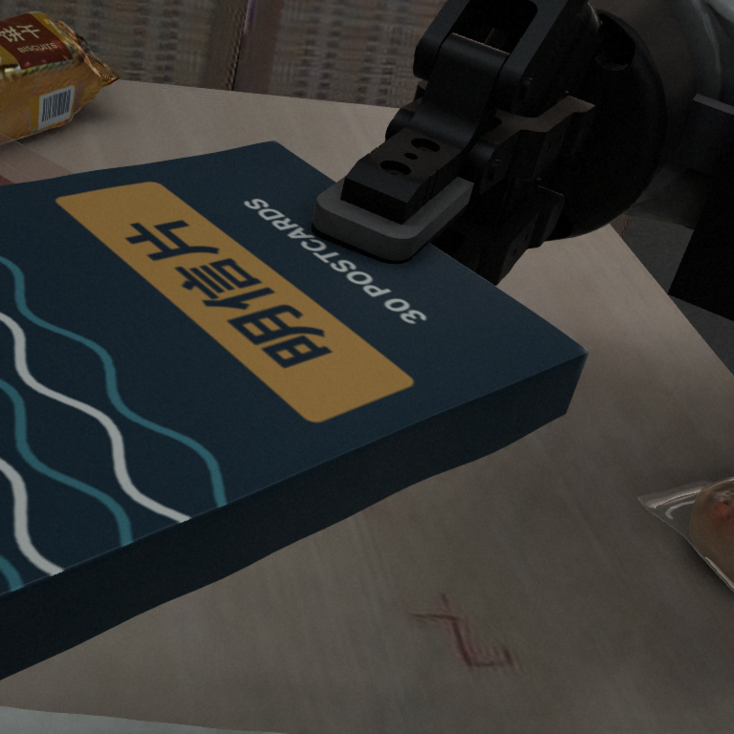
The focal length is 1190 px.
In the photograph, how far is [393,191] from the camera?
0.237 metres

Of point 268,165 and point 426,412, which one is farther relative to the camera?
point 268,165

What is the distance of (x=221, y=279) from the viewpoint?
219 millimetres

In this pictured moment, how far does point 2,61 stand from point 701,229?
0.457m

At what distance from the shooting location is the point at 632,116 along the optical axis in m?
0.331

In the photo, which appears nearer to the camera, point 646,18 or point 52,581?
point 52,581

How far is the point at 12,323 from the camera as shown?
0.194m

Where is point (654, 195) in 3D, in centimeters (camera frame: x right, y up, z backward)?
(9.5, 5.6, -39.3)

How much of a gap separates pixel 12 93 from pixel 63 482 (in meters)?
0.566

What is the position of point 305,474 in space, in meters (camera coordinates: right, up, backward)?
(-0.009, -0.016, -0.179)

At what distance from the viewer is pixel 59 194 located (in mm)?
233

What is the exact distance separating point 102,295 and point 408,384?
55 millimetres

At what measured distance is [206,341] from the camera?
201 millimetres

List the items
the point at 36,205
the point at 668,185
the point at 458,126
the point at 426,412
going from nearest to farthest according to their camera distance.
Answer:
the point at 426,412 → the point at 36,205 → the point at 458,126 → the point at 668,185

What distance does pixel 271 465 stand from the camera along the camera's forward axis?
178mm

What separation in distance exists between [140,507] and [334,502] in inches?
1.45

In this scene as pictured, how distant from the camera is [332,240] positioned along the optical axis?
239mm

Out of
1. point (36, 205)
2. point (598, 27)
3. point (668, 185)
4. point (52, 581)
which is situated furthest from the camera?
point (668, 185)

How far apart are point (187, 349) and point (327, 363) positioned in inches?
0.93

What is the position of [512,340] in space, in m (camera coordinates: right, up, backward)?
(0.027, 0.005, -0.221)

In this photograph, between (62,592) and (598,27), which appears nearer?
(62,592)

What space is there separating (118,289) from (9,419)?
1.66 inches

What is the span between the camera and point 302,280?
0.736 ft
